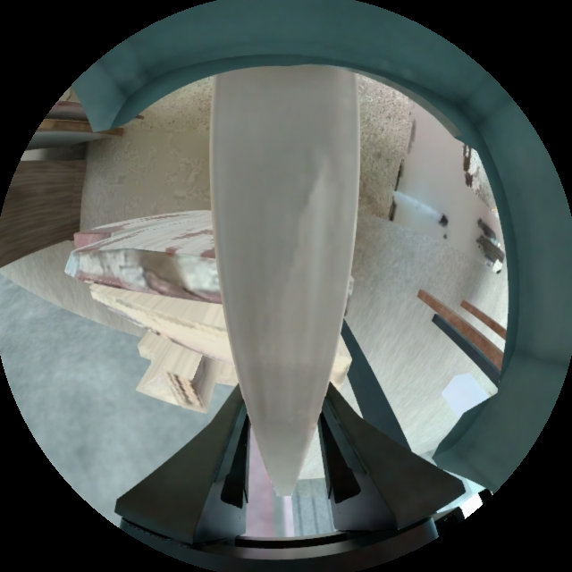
<question>What distance is the paint-peeled wooden plank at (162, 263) from the robot's fingertips? Answer in a sentence.</question>
<answer>The Euclidean distance from the gripper fingertips to the paint-peeled wooden plank is 9.6 cm.</answer>
